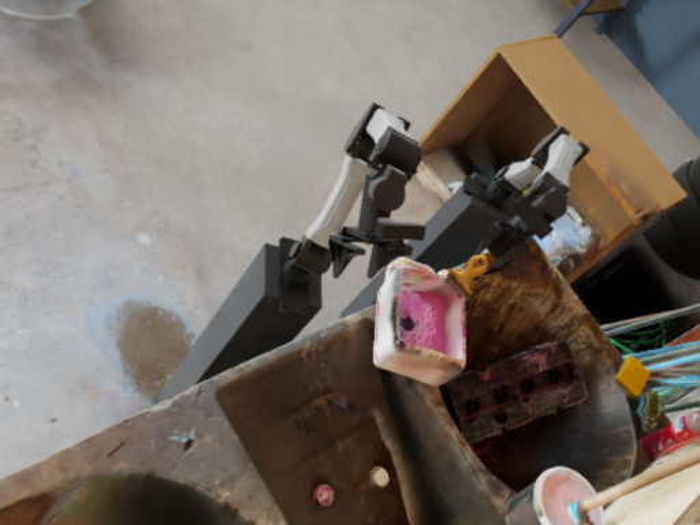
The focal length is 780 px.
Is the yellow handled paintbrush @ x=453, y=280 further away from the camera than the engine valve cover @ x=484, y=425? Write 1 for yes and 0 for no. 0
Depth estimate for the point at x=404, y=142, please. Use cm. 139 centimetres
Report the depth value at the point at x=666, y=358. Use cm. 217 centimetres
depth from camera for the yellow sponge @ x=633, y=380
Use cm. 210 centimetres
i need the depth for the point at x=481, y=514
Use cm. 172 centimetres
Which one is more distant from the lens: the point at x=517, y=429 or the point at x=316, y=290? the point at x=517, y=429
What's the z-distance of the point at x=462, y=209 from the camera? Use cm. 226 centimetres
